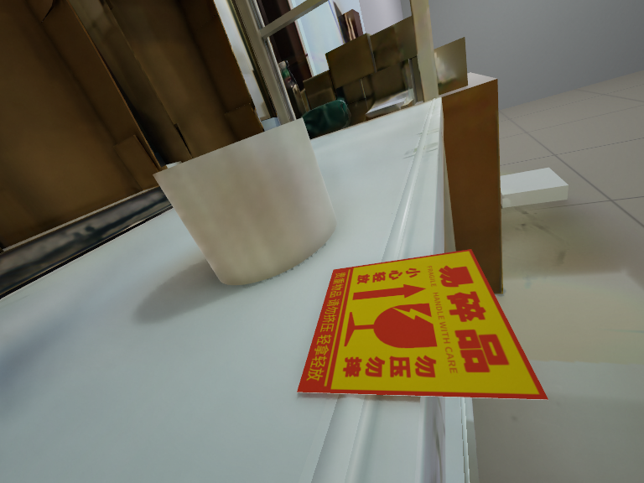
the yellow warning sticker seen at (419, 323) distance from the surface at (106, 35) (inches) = 25.6
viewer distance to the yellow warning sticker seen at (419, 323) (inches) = 2.6
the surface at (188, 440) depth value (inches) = 2.4
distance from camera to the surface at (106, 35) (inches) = 17.0
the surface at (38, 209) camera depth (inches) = 14.4
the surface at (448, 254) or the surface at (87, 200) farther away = surface at (87, 200)
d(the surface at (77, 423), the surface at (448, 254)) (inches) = 5.0
